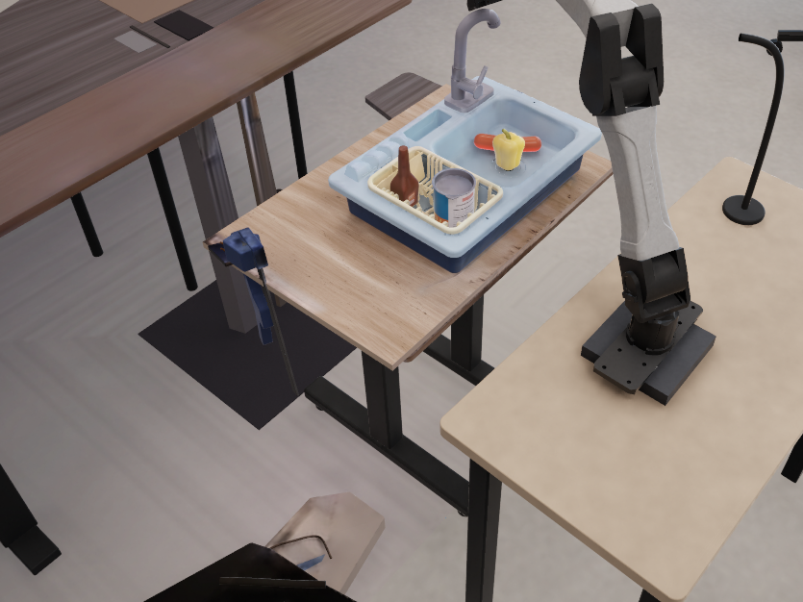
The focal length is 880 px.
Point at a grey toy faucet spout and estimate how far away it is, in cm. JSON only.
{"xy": [463, 34], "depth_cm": 143.2}
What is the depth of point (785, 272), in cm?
140.8
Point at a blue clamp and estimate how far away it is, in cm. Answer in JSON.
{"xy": [251, 251], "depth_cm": 127.2}
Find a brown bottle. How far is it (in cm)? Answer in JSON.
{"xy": [404, 186], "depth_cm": 133.3}
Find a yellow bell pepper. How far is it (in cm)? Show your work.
Pixel: (503, 149)
Edge pixels: (501, 168), (511, 132)
Apparent size = √((511 - 501)² + (168 - 132)²) = 37 px
True size ≈ 6.2 cm
Depth = focal length × true size / apparent size = 880 × 6.2 / 37 = 147.5 cm
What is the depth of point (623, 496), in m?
1.11
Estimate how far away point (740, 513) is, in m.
1.10
